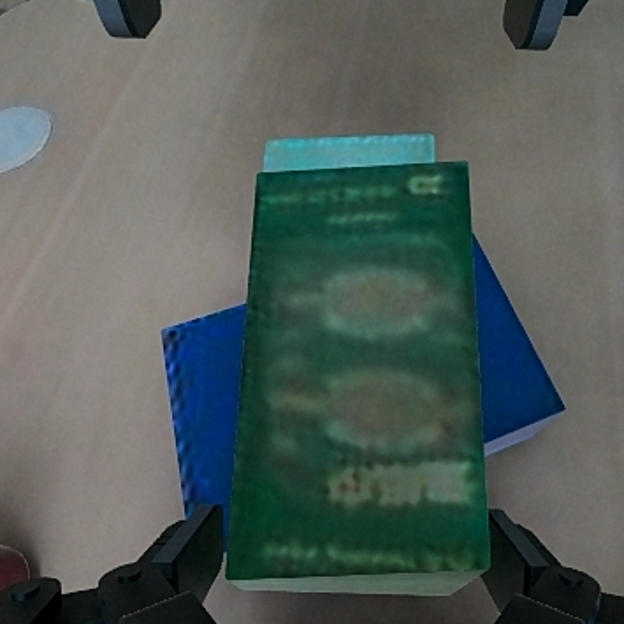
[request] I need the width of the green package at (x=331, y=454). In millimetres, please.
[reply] Maybe 78 millimetres.
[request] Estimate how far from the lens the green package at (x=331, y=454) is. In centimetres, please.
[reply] Depth: 12.9 centimetres.
